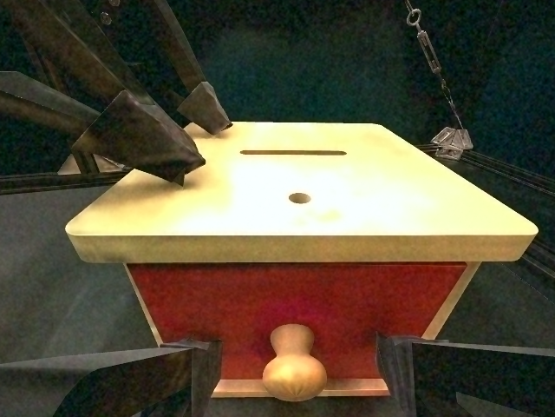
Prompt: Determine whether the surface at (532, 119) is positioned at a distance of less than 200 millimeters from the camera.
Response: No

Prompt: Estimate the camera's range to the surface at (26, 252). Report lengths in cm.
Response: 22.5 centimeters

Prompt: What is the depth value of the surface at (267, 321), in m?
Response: 0.100 meters

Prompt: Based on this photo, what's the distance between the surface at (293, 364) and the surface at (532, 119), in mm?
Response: 497 millimeters

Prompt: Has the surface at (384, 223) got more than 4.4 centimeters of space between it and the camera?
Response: Yes

